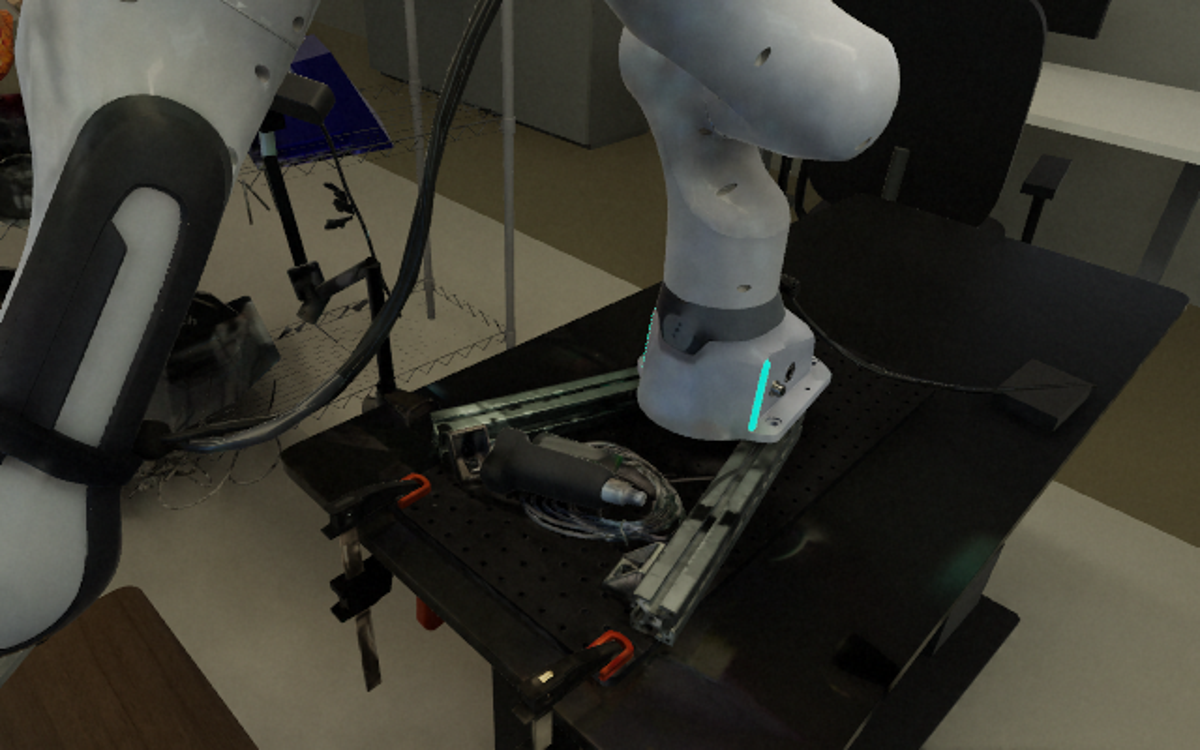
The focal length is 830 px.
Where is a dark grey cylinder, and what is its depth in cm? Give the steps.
Location: (522, 464)
Opposite edges: (560, 500), (569, 440)
Size in pixels = √((569 - 560)² + (500 - 440)²) = 61 px
True size ≈ 6.0 cm
Depth = focal length · true size / size in pixels = 830 · 6.0 / 61 = 81.6 cm
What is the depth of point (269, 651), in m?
1.571
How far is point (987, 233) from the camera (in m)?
1.470
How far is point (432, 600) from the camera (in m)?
0.717
